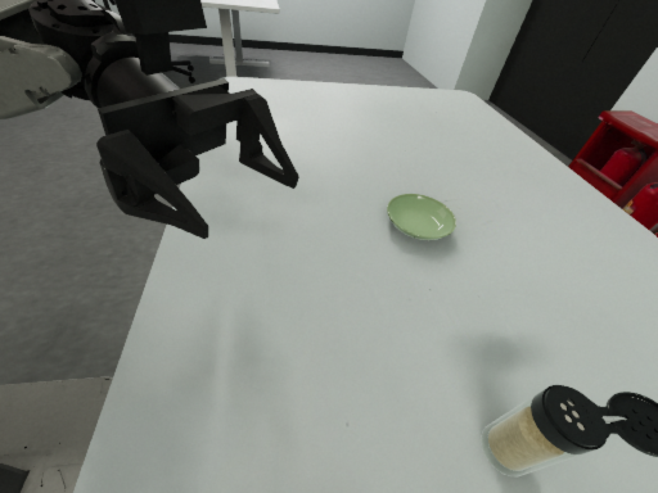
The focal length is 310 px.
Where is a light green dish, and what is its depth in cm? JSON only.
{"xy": [420, 225], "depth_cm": 45.5}
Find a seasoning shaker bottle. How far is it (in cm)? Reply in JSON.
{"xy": [566, 414], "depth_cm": 19.3}
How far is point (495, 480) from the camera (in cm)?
24.4
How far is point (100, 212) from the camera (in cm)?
156.6
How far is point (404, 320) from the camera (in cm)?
34.1
